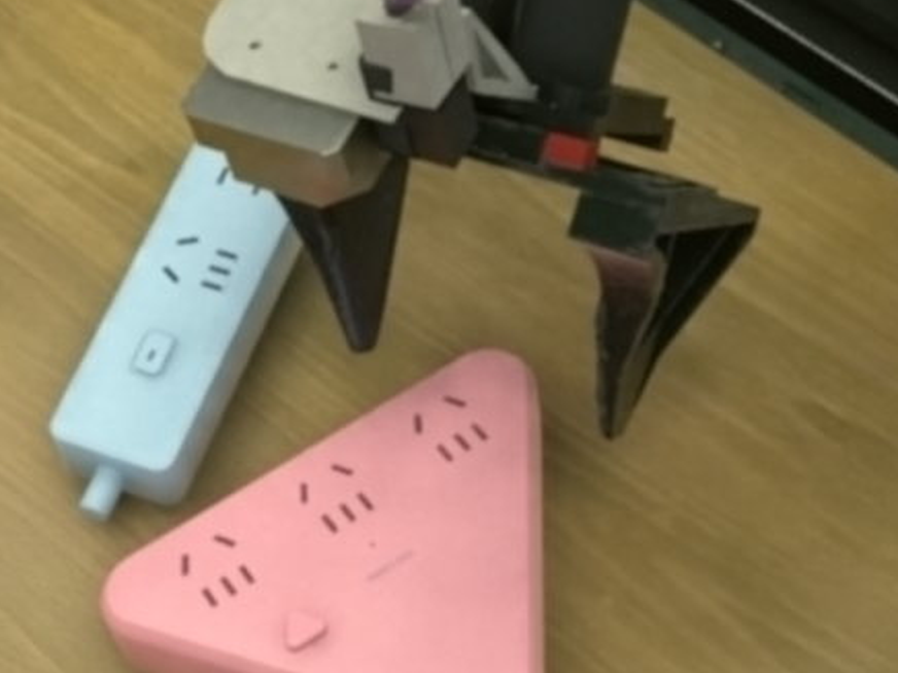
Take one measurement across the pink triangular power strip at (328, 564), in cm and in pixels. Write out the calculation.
Physical size ≈ 12.6 cm
Edge pixels: (117, 564), (541, 564)
Size in pixels = 541 − 117 = 424 px
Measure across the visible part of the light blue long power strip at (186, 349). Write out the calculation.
Physical size ≈ 4.8 cm
Edge pixels: (108, 310), (239, 376)
Size in pixels = √((239 − 108)² + (376 − 310)²) = 147 px
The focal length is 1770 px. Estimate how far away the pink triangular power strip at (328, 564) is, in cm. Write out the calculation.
Distance from the camera = focal length × physical size ÷ size in pixels = 1770 × 12.6 ÷ 424 = 52.6 cm
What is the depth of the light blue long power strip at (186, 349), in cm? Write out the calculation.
Distance from the camera = focal length × physical size ÷ size in pixels = 1770 × 4.8 ÷ 147 = 57.8 cm
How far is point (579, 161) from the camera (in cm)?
42.3
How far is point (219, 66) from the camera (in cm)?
39.7
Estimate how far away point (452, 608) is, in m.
0.508
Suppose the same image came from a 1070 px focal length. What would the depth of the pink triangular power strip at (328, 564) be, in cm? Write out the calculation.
Distance from the camera = focal length × physical size ÷ size in pixels = 1070 × 12.6 ÷ 424 = 31.8 cm
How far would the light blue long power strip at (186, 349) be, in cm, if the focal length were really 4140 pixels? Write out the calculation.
Distance from the camera = focal length × physical size ÷ size in pixels = 4140 × 4.8 ÷ 147 = 135.2 cm
